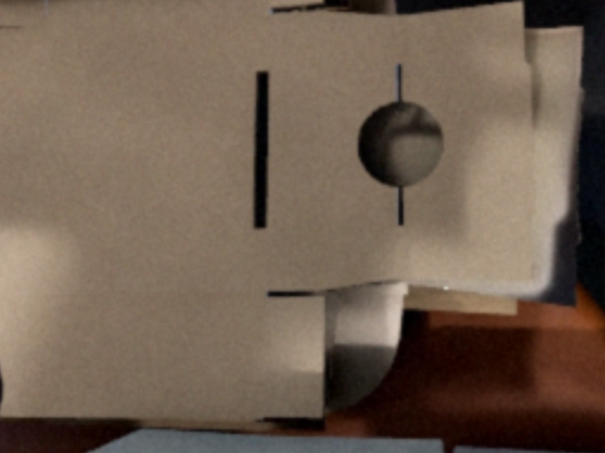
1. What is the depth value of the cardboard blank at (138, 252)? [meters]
The depth is 0.193 meters.
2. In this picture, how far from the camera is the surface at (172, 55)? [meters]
Its depth is about 0.195 meters.
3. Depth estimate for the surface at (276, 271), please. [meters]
Approximately 0.183 meters.
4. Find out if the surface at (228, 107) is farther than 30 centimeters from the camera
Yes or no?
no
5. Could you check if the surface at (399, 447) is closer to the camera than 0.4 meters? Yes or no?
yes
